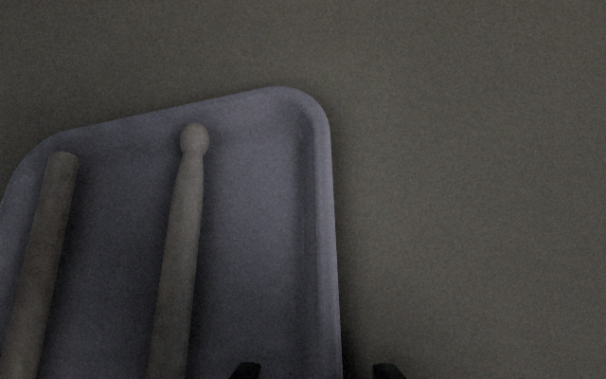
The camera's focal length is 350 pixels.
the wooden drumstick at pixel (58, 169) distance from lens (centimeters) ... 19
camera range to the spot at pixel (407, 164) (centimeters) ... 15
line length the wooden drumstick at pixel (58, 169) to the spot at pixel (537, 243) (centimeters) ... 23
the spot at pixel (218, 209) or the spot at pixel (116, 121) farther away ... spot at pixel (116, 121)
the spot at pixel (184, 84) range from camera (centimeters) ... 21
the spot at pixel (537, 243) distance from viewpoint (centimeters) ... 13
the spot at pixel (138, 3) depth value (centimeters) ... 27
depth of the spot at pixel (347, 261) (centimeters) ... 14
